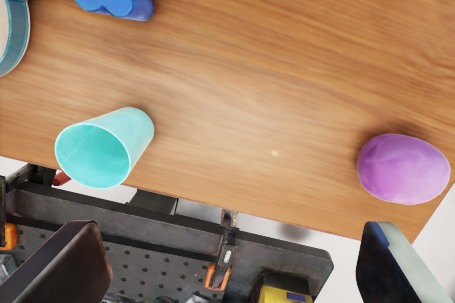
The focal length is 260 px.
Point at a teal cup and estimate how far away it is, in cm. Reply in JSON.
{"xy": [95, 164], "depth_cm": 20.2}
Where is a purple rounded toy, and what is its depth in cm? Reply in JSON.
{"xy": [395, 162], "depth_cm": 20.3}
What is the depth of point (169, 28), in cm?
20.6
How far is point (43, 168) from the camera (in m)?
0.342
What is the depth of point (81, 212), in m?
0.327
